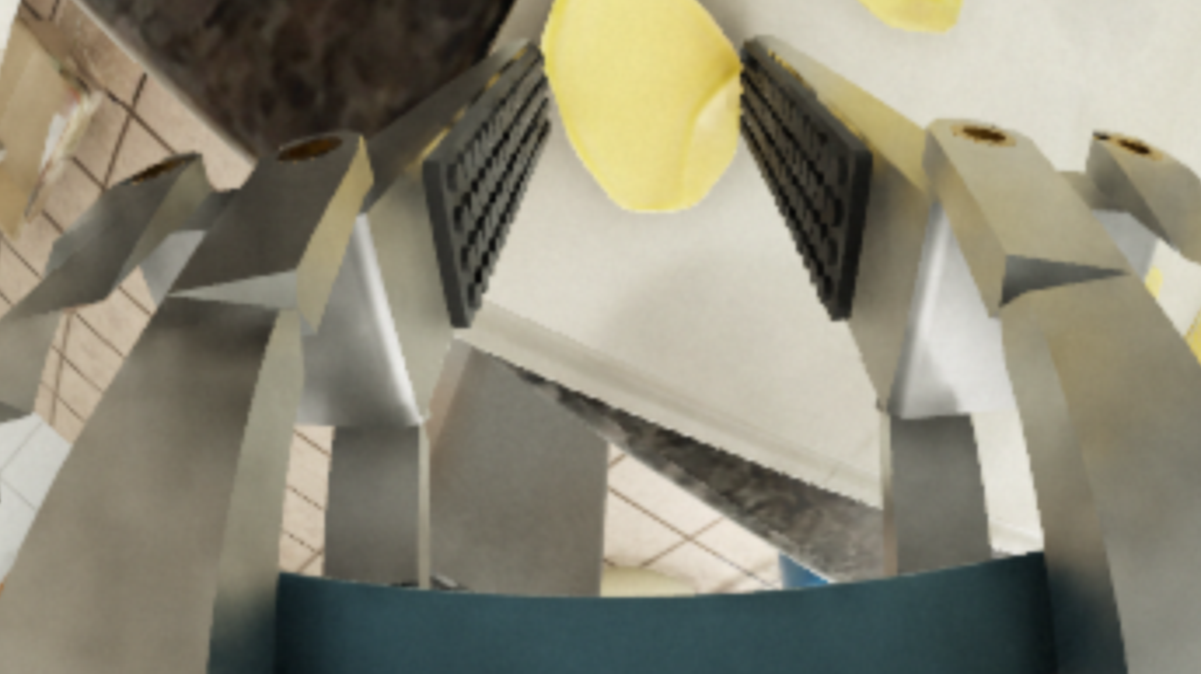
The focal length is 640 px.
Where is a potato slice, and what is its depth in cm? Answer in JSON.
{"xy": [668, 116], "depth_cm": 12.8}
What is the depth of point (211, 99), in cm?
14.5
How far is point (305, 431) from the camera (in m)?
1.437
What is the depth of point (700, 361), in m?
0.177
